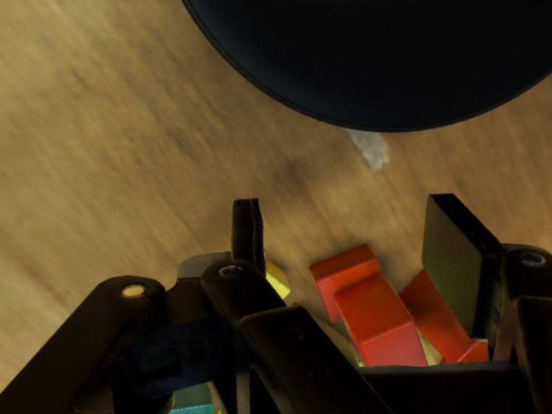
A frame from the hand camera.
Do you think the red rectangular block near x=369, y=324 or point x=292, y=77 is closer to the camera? point x=292, y=77
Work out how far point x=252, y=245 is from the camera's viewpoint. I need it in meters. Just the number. 0.140
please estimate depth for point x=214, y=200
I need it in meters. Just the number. 0.293
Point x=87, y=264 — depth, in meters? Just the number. 0.294
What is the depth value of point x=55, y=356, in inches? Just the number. 3.9
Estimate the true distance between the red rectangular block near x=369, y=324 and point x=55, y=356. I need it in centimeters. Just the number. 20.0
